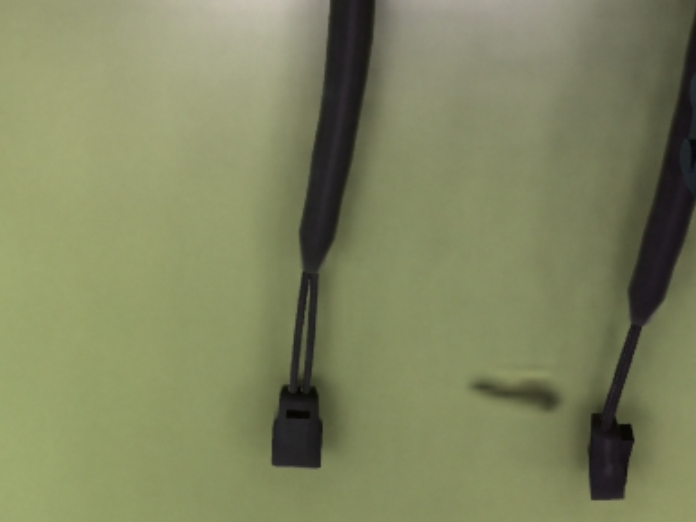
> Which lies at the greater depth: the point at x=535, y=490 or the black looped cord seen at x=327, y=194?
The point at x=535, y=490 sits farther back.
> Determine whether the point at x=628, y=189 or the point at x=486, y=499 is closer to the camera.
the point at x=628, y=189
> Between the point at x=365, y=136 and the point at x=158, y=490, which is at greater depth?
The point at x=158, y=490.
